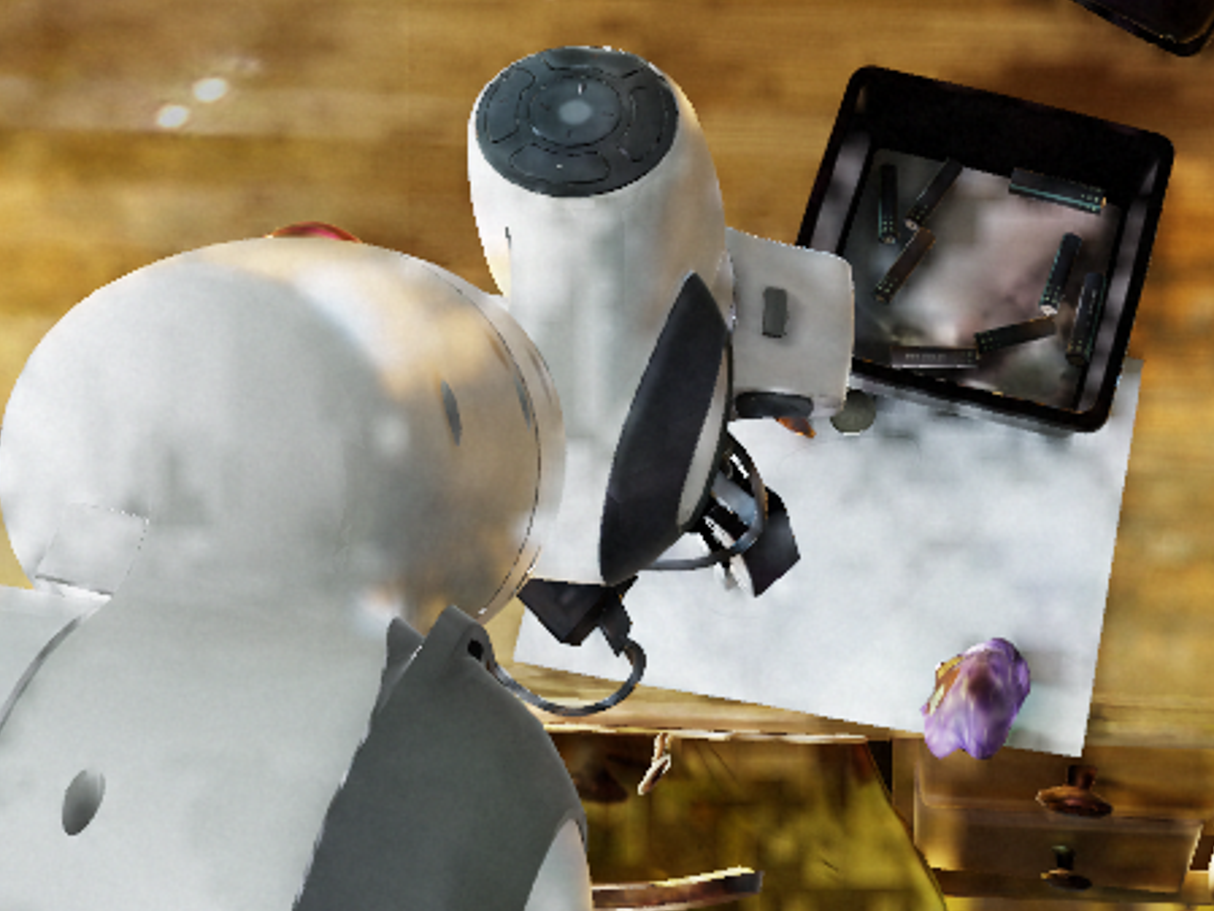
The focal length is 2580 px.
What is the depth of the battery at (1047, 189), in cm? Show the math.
True size ≈ 5.0 cm
Endpoints: (1011, 180), (1105, 204)
Apparent size = √((1105 − 1011)² + (204 − 180)²) = 97 px
Depth = focal length × true size / apparent size = 2580 × 5.0 / 97 = 133.0 cm
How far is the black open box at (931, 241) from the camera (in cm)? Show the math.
True size ≈ 17.3 cm
Endpoints: (806, 210), (1140, 294)
Apparent size = √((1140 − 806)² + (294 − 210)²) = 344 px
Depth = focal length × true size / apparent size = 2580 × 17.3 / 344 = 129.8 cm
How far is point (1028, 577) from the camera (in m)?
1.273
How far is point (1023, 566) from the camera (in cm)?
127.5
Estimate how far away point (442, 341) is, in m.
0.591
